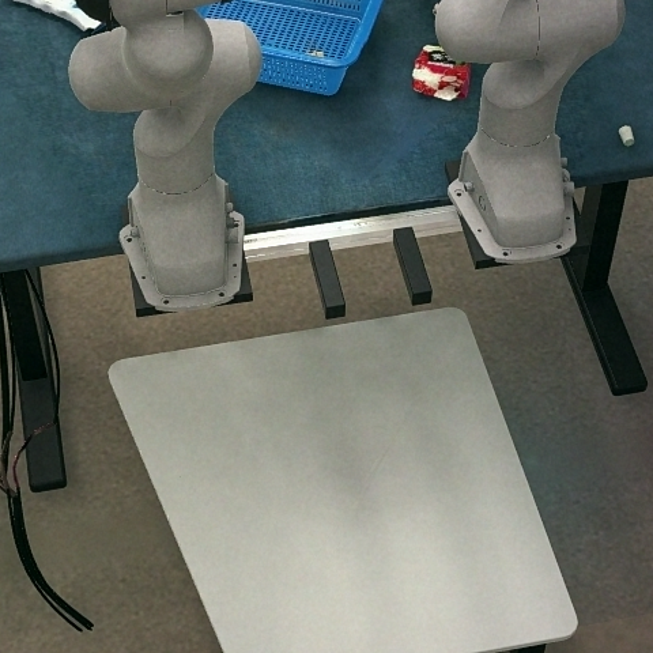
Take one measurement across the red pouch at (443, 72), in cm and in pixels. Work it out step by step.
Physical span ≈ 9.0 cm
Edge pixels: (415, 66), (469, 79)
Apparent span = √((469 − 415)² + (79 − 66)²) = 56 px
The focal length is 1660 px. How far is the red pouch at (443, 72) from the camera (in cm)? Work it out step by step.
Distance = focal length × physical span / apparent span = 1660 × 9.0 / 56 = 266.8 cm
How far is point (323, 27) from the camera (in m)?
2.75
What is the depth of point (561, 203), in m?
2.40
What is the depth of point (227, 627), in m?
2.70
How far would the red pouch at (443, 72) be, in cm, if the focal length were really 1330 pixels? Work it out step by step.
Distance = focal length × physical span / apparent span = 1330 × 9.0 / 56 = 213.8 cm
